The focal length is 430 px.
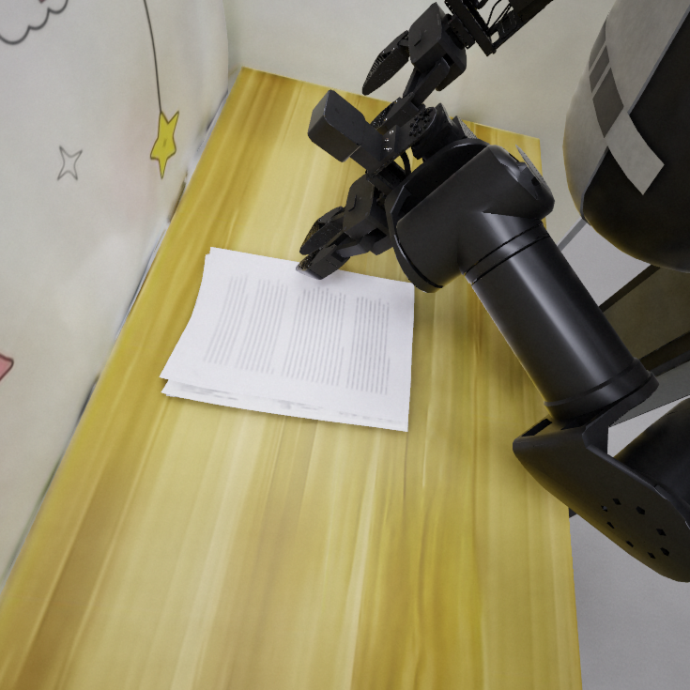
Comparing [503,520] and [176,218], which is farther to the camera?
[176,218]

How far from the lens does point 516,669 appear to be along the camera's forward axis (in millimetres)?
458

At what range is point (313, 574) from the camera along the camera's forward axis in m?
0.472

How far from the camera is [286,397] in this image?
54.1 centimetres

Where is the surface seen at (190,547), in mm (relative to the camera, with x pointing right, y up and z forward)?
(-166, -218, 468)

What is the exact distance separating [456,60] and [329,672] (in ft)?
2.285

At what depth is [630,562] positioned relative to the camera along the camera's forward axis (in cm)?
124.3

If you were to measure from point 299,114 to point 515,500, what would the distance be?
0.732 m

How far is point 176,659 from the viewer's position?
425mm

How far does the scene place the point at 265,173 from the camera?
0.720m

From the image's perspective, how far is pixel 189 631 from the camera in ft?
1.431

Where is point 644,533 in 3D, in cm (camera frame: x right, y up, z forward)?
(19.3, -12.1, 28.0)

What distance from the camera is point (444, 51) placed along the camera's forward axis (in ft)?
1.685

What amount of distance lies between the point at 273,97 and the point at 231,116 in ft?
0.319

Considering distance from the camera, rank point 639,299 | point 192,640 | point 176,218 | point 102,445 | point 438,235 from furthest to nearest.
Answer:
1. point 176,218
2. point 639,299
3. point 102,445
4. point 192,640
5. point 438,235

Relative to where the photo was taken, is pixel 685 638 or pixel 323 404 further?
pixel 685 638

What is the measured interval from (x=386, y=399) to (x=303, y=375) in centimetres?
11.1

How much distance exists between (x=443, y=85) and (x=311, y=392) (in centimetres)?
42.8

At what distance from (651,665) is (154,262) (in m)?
1.524

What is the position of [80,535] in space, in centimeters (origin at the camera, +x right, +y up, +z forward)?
(-27.9, -20.1, 46.0)

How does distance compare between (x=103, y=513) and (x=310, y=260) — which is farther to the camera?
(x=310, y=260)

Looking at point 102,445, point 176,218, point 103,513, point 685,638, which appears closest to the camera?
point 103,513

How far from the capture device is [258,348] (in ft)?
1.854
